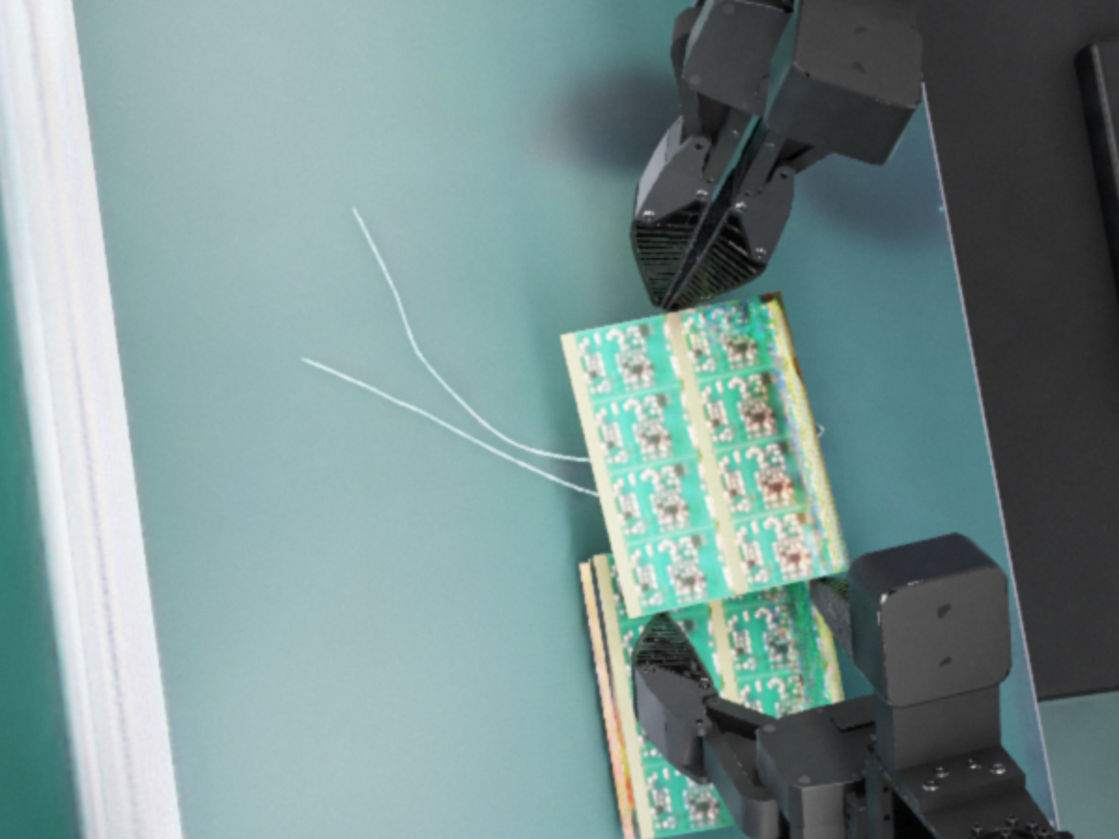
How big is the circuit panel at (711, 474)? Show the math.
True span ≈ 12.2 cm
Edges: (671, 312), (740, 593)
Span in the image = sqrt((740 - 671)^2 + (593 - 312)^2) = 289 px
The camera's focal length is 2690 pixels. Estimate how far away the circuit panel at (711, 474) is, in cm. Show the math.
Depth = focal length * true span / span in the image = 2690 * 12.2 / 289 = 113.6 cm
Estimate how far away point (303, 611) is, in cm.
116.8
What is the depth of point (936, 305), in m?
1.233
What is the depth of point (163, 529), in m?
1.166
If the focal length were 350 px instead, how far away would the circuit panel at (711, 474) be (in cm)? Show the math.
Depth = focal length * true span / span in the image = 350 * 12.2 / 289 = 14.8 cm
